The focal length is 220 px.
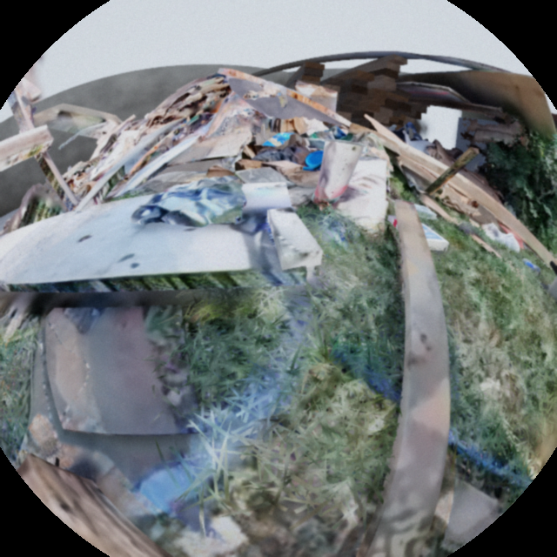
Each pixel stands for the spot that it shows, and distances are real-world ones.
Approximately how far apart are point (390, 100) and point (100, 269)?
57.25 inches

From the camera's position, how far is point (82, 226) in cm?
23.0

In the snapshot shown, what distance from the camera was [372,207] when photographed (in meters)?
0.31

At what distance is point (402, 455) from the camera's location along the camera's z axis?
7.8cm

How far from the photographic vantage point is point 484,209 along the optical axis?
0.46m

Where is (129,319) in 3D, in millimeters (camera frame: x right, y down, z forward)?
(-126, 35, 159)

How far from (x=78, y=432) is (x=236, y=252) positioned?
0.18 m

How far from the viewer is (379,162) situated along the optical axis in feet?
1.51

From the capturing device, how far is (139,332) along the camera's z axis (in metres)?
0.15

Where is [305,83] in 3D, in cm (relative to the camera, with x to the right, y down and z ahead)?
(11.9, -87.4, 73.6)

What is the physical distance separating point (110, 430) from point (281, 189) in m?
0.32

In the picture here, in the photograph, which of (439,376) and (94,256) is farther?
(94,256)

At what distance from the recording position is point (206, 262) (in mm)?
147

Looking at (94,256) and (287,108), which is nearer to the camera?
(94,256)

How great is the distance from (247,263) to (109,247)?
0.15 metres

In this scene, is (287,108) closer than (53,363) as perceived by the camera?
No

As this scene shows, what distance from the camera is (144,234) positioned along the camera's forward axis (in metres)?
0.19
